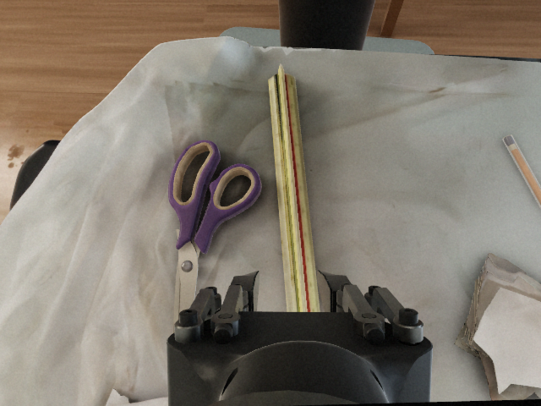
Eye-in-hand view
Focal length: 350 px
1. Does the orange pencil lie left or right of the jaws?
right
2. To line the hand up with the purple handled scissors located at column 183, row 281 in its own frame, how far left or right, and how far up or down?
left by 82mm, then down by 17mm
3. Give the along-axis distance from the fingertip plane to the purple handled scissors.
38mm
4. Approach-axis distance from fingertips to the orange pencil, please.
57mm
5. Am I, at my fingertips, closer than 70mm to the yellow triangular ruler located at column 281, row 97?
no
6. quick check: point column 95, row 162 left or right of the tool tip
left
